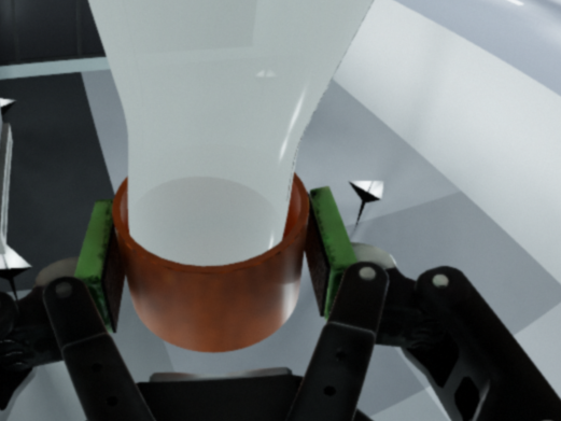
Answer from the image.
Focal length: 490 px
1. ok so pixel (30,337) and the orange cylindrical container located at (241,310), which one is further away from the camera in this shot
the orange cylindrical container located at (241,310)
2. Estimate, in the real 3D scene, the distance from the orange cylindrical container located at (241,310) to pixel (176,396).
40 mm
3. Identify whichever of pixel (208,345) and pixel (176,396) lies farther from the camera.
pixel (208,345)
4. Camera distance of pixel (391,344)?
130 mm
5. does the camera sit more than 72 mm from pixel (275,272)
yes
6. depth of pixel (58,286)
114 mm
